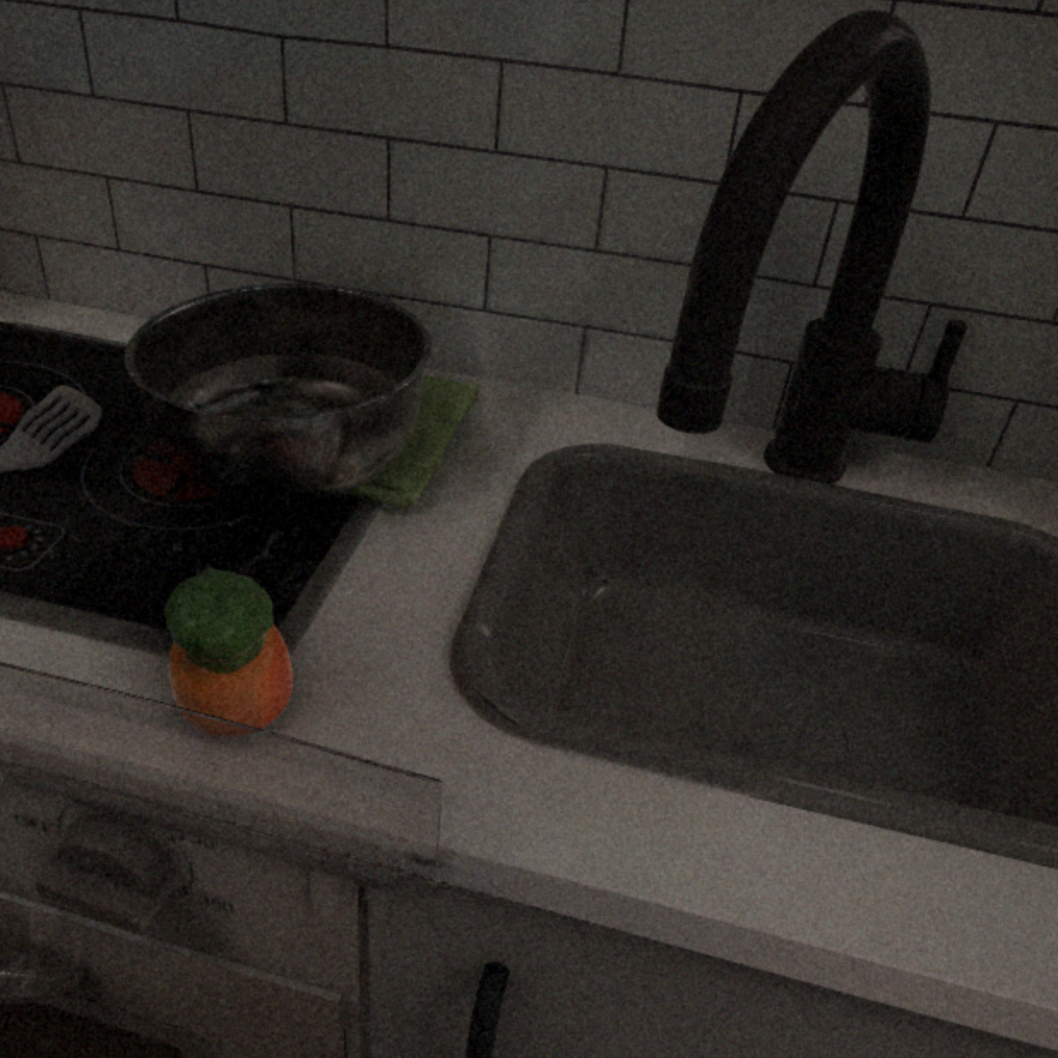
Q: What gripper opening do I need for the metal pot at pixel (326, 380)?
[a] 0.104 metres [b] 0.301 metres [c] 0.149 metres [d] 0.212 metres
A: a
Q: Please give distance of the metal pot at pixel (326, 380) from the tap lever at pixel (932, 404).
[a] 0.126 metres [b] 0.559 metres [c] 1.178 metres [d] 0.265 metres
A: d
